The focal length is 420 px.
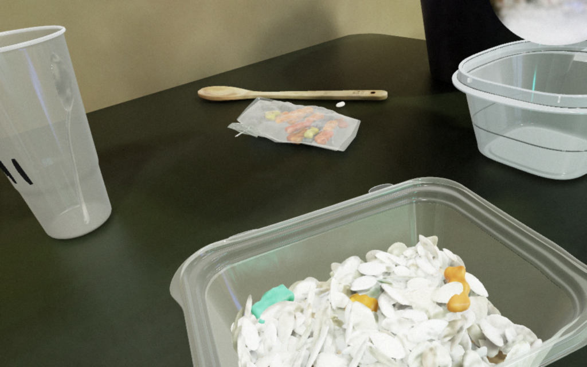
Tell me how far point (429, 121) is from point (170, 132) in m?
0.344

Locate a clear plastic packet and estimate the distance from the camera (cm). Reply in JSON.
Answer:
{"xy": [270, 121], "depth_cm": 51.1}

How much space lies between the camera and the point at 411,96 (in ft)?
1.916

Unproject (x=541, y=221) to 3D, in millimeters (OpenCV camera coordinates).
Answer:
(195, 30, 328)

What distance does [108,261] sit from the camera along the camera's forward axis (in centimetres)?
35.1

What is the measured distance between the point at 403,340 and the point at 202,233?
21.0 centimetres

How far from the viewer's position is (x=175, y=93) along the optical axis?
28.69 inches

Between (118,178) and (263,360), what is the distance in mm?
331

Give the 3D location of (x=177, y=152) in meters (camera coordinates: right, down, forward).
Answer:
(-0.144, -0.038, 0.519)

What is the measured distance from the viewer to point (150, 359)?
26.2 cm

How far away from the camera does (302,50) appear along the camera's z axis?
2.894ft

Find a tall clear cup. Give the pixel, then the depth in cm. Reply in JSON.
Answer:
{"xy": [54, 113], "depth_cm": 32.7}

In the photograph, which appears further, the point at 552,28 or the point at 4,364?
the point at 552,28

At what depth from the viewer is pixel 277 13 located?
0.829 metres

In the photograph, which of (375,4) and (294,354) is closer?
(294,354)

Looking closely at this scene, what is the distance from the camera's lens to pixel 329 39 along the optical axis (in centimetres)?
92.5

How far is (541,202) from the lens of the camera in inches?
13.68

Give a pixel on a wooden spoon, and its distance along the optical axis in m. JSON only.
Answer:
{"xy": [371, 94], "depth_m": 0.583}

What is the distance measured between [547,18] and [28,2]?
653 mm

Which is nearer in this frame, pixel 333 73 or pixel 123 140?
pixel 123 140
